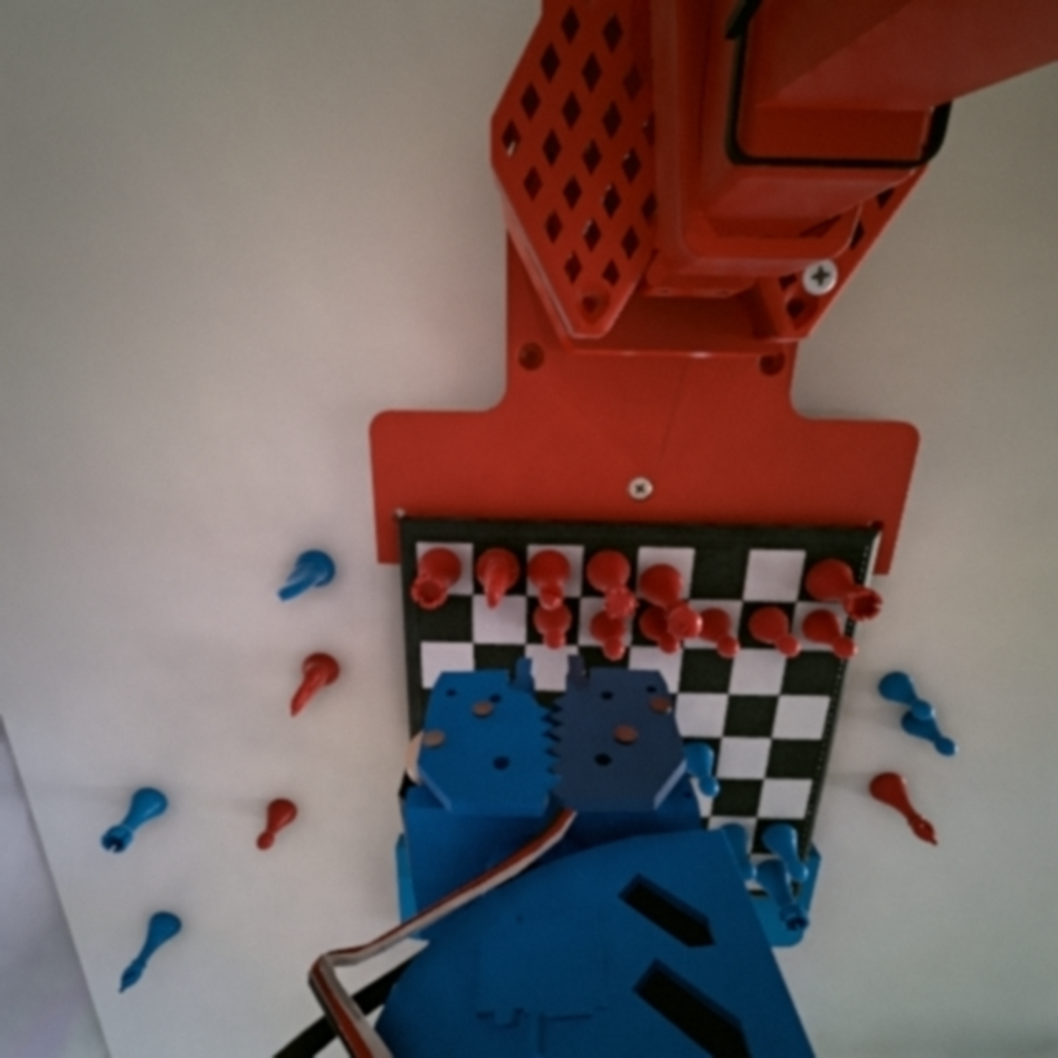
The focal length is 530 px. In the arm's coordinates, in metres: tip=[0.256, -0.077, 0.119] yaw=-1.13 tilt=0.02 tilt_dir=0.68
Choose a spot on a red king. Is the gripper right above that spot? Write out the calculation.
Red king: pixel (652, 581)
Going straight down, the gripper lands at: (522, 621)
Gap right in the image ~ 0.050 m
Gap up in the image ~ 0.021 m
Image right, in the arm's axes = (cos(yaw), sin(yaw)) = (cos(-1.13), sin(-1.13)) = (0.427, -0.904)
Image up, in the arm's axes = (-sin(yaw), cos(yaw)) = (0.904, 0.427)
Move = gap right * image right + gap up * image up = 0.050 * (0.427, -0.904) + 0.021 * (0.904, 0.427) = (0.040, -0.036) m
Goal = tip + move = (0.256, -0.077) + (0.040, -0.036) = (0.296, -0.113) m
Length of the move = sqrt(0.040**2 + (-0.036)**2) = 0.054 m
Lined up (within 0.02 m)? 0.054 >= 0.02, so no
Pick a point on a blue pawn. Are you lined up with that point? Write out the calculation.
Blue pawn: pixel (695, 762)
Going straight down, the gripper lands at: (522, 621)
Gap right in the image ~ 0.073 m
Gap up in the image ~ -0.062 m
Image right, in the arm's axes = (cos(yaw), sin(yaw)) = (cos(-1.13), sin(-1.13)) = (0.427, -0.904)
Image up, in the arm's axes = (-sin(yaw), cos(yaw)) = (0.904, 0.427)
Move = gap right * image right + gap up * image up = 0.073 * (0.427, -0.904) + (-0.062) * (0.904, 0.427) = (-0.025, -0.092) m
Goal = tip + move = (0.256, -0.077) + (-0.025, -0.092) = (0.231, -0.169) m
Length of the move = sqrt((-0.025)**2 + (-0.092)**2) = 0.095 m
Lined up (within 0.02 m)? 0.095 >= 0.02, so no
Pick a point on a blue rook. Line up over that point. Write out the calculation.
Blue rook: pixel (146, 805)
Going straight down, the gripper lands at: (522, 621)
Gap right in the image ~ -0.183 m
Gap up in the image ~ -0.103 m
Image right, in the arm's axes = (cos(yaw), sin(yaw)) = (cos(-1.13), sin(-1.13)) = (0.427, -0.904)
Image up, in the arm's axes = (-sin(yaw), cos(yaw)) = (0.904, 0.427)
Move = gap right * image right + gap up * image up = -0.183 * (0.427, -0.904) + (-0.103) * (0.904, 0.427) = (-0.171, 0.121) m
Goal = tip + move = (0.256, -0.077) + (-0.171, 0.121) = (0.085, 0.044) m
Length of the move = sqrt((-0.171)**2 + 0.121**2) = 0.209 m
Lined up before moving (within 0.02 m)? 0.209 >= 0.02, so no
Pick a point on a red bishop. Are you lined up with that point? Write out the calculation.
Red bishop: pixel (890, 789)
Going straight down, the gripper lands at: (522, 621)
Gap right in the image ~ 0.174 m
Gap up in the image ~ -0.093 m
Image right, in the arm's axes = (cos(yaw), sin(yaw)) = (cos(-1.13), sin(-1.13)) = (0.427, -0.904)
Image up, in the arm's axes = (-sin(yaw), cos(yaw)) = (0.904, 0.427)
Move = gap right * image right + gap up * image up = 0.174 * (0.427, -0.904) + (-0.093) * (0.904, 0.427) = (-0.010, -0.197) m
Goal = tip + move = (0.256, -0.077) + (-0.010, -0.197) = (0.246, -0.274) m
Length of the move = sqrt((-0.010)**2 + (-0.197)**2) = 0.197 m
Lined up (within 0.02 m)? 0.197 >= 0.02, so no
